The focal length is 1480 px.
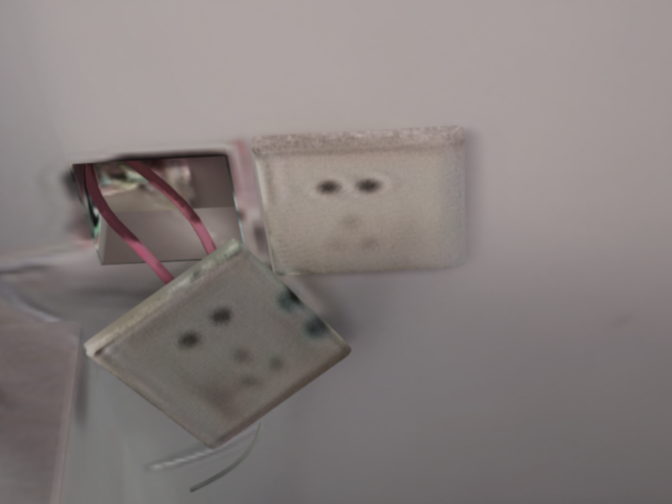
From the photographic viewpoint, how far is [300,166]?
0.603 metres

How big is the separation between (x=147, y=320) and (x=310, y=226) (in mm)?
80

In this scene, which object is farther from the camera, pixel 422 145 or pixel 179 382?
pixel 179 382

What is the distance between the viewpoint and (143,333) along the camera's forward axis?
63.4 centimetres

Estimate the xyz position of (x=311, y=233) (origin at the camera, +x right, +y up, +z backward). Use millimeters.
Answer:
(-10, 8, -637)

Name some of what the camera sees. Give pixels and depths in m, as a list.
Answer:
- white wall sockets [334,214]: 0.627 m

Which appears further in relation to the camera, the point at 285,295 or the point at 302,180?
the point at 285,295

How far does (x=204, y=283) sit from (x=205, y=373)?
0.046m

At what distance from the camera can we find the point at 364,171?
1.986 ft

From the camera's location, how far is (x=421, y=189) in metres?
0.614

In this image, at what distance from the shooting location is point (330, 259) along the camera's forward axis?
0.652 meters

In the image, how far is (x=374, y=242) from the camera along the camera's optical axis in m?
0.643

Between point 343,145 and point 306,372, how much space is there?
0.130m

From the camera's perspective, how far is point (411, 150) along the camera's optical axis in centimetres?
59.5

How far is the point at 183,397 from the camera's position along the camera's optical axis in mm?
657

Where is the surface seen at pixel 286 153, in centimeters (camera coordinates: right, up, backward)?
(-2.0, 3.9, -59.7)

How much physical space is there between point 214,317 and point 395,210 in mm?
92
